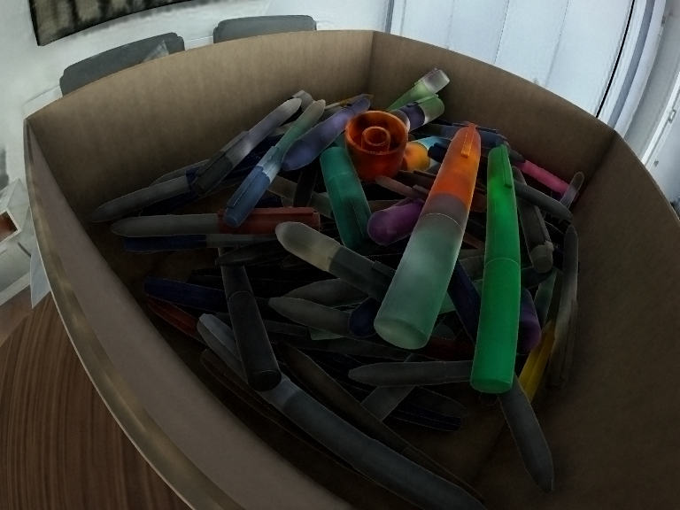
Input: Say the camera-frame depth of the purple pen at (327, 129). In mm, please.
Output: Approx. 121 mm
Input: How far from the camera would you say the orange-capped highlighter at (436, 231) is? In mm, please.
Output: Approx. 74 mm
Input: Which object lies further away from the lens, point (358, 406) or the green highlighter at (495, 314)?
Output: Point (358, 406)
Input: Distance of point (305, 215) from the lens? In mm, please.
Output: Approx. 99 mm
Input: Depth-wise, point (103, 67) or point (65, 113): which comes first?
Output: Point (65, 113)
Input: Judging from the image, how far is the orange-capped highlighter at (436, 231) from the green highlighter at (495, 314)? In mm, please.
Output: Approx. 27 mm
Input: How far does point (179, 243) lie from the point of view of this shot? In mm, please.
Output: Approx. 112 mm
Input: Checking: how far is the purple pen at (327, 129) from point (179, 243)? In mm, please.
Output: Approx. 81 mm
